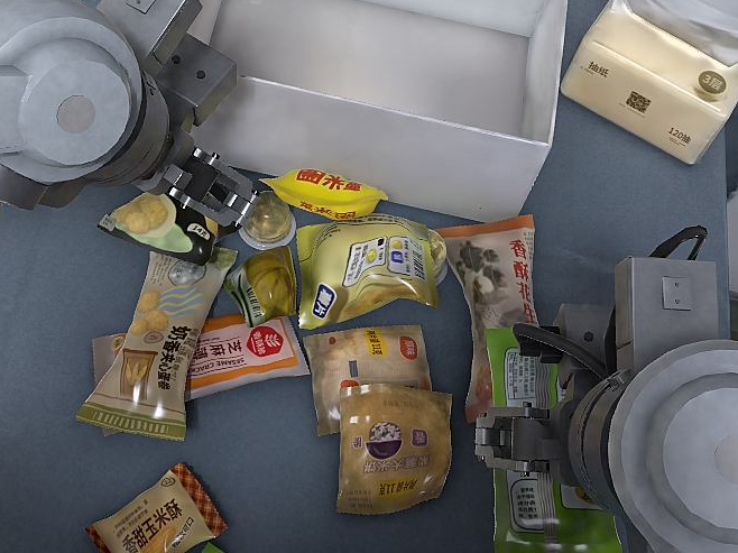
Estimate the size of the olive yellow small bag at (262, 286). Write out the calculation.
Real size ≈ 5.3 cm
Edge pixels: (231, 297), (295, 276)
Apparent size = √((295 − 231)² + (297 − 276)²) = 67 px
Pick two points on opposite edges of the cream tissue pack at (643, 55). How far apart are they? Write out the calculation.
Real size ≈ 13.6 cm
Edge pixels: (590, 28), (736, 102)
Apparent size = √((736 − 590)² + (102 − 28)²) = 164 px
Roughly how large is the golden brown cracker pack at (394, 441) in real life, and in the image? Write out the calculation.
Real size ≈ 8.8 cm
Edge pixels: (393, 512), (396, 385)
Apparent size = √((396 − 393)² + (512 − 385)²) = 127 px
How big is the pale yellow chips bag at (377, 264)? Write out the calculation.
Real size ≈ 10.3 cm
Edge pixels: (301, 278), (430, 255)
Apparent size = √((430 − 301)² + (278 − 255)²) = 131 px
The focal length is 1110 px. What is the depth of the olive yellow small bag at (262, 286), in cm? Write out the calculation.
Depth = focal length × real size / apparent size = 1110 × 5.3 / 67 = 87.8 cm
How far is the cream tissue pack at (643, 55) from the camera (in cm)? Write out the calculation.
Depth = focal length × real size / apparent size = 1110 × 13.6 / 164 = 92.0 cm
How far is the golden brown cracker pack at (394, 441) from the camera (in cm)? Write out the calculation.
Depth = focal length × real size / apparent size = 1110 × 8.8 / 127 = 76.9 cm
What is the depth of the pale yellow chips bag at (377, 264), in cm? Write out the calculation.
Depth = focal length × real size / apparent size = 1110 × 10.3 / 131 = 87.3 cm
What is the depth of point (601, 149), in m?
0.983
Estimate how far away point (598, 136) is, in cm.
99.0
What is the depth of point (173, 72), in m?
0.720
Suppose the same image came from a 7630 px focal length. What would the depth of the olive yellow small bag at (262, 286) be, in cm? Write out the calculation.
Depth = focal length × real size / apparent size = 7630 × 5.3 / 67 = 603.6 cm
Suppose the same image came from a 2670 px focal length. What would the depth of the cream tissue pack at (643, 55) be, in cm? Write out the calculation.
Depth = focal length × real size / apparent size = 2670 × 13.6 / 164 = 221.4 cm
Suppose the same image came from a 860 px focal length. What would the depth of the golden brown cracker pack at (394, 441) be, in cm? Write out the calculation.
Depth = focal length × real size / apparent size = 860 × 8.8 / 127 = 59.6 cm
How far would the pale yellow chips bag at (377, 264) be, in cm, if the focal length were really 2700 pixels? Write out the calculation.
Depth = focal length × real size / apparent size = 2700 × 10.3 / 131 = 212.3 cm
